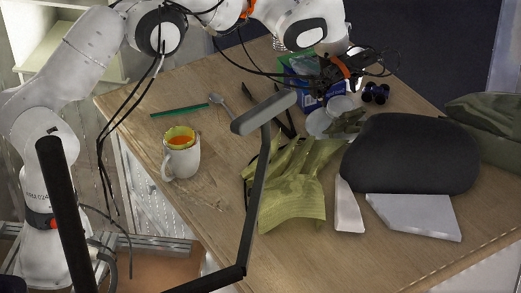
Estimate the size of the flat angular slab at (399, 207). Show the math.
True size ≈ 20.8 cm
Edge pixels: (368, 202), (455, 218)
Size in the image = √((455 - 368)² + (218 - 202)²) = 88 px
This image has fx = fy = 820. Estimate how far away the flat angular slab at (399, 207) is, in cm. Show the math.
Depth = focal length · true size / size in the image = 820 · 20.8 / 88 = 193.8 cm
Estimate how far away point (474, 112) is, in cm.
204.7
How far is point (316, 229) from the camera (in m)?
1.932
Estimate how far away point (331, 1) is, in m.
1.941
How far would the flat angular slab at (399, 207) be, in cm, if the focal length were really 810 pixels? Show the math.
Depth = focal length · true size / size in the image = 810 · 20.8 / 88 = 191.5 cm
